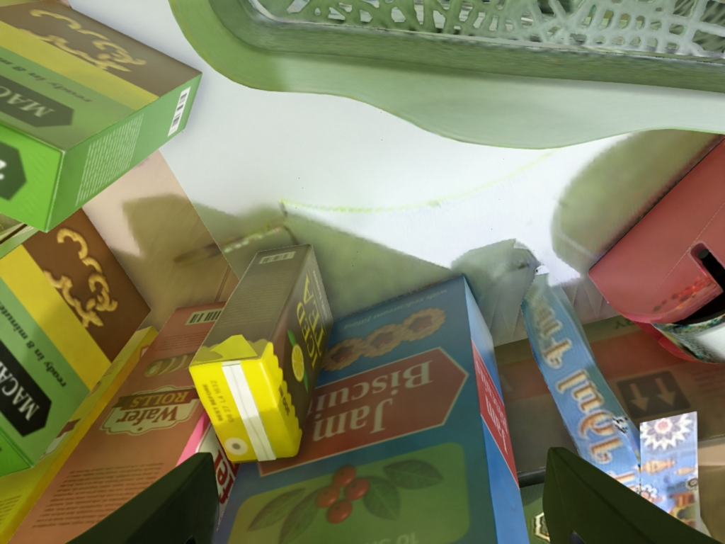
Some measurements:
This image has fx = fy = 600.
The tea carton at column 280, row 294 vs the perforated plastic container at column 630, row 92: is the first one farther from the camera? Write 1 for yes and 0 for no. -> 1
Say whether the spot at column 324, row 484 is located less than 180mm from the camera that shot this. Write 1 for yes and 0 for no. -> 0
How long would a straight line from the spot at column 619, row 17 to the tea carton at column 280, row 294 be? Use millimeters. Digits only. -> 218
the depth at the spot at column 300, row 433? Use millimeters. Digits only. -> 314
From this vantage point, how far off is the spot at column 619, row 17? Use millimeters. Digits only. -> 161
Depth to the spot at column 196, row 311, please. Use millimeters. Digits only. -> 408
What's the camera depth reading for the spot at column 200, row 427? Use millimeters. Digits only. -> 301
